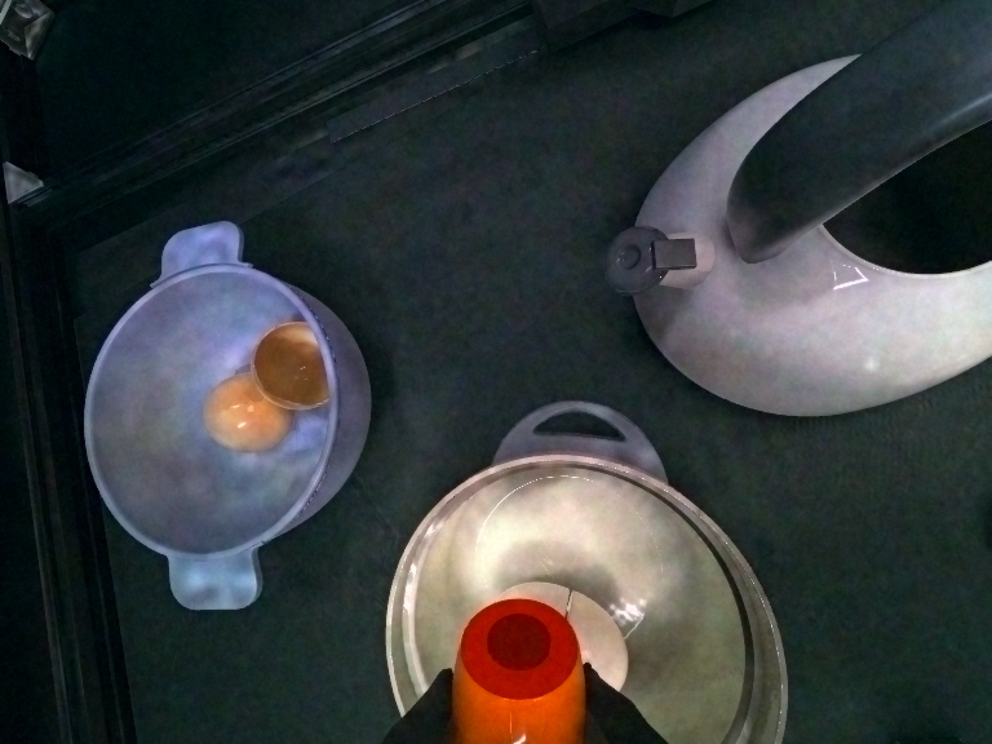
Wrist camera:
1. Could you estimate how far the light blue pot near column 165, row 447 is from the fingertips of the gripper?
19.5 cm
